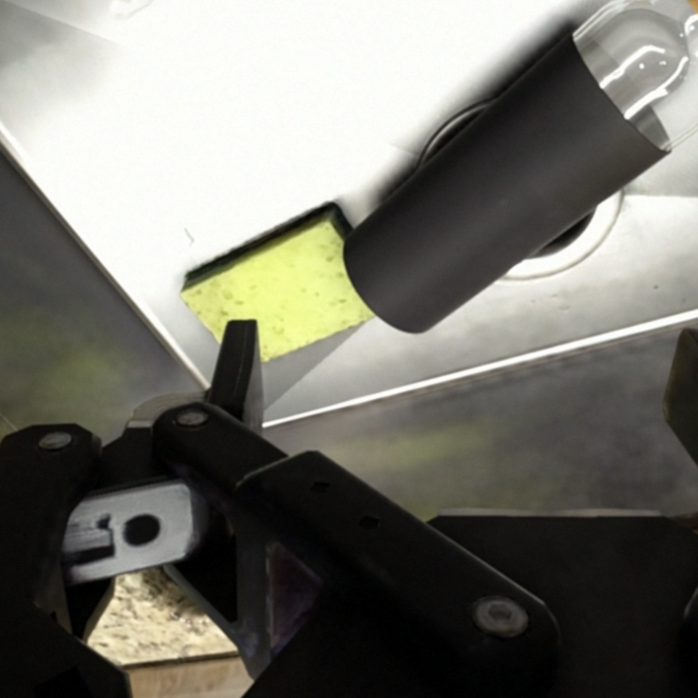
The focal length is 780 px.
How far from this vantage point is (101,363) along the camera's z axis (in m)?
0.48

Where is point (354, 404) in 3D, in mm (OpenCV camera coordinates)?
(4, 39, 552)

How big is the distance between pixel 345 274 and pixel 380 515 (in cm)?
38.0

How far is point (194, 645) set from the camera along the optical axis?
50.1cm

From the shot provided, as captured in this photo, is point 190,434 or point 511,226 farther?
point 511,226

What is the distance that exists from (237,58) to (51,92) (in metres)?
0.11

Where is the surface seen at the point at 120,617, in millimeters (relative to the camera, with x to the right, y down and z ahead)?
(-143, 168, 494)

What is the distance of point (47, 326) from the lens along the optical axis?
1.488 feet

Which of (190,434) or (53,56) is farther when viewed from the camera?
(53,56)

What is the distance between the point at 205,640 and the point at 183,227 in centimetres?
25.8

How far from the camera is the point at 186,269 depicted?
19.71 inches

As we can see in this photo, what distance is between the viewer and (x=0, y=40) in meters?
0.42

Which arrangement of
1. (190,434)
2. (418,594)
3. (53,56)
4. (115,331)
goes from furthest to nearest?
(115,331) → (53,56) → (190,434) → (418,594)

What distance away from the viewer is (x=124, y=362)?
0.50m

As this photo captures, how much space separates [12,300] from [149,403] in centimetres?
34.5

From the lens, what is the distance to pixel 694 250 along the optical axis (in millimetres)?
432

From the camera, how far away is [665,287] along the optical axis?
0.45 m
